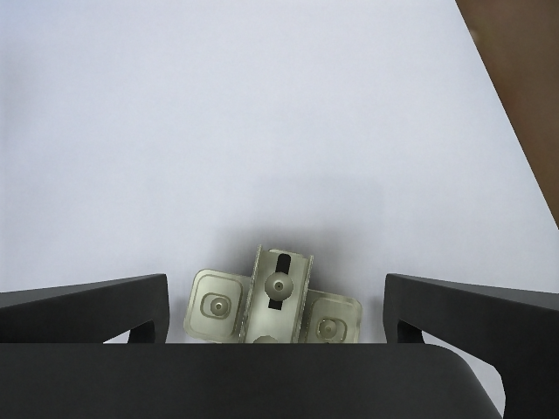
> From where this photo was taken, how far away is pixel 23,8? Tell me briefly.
Roughly 6.6 in from the viewpoint.
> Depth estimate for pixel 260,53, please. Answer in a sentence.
It's roughly 6.4 in from the lens.
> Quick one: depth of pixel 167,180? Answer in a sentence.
I'd estimate 6.1 in.
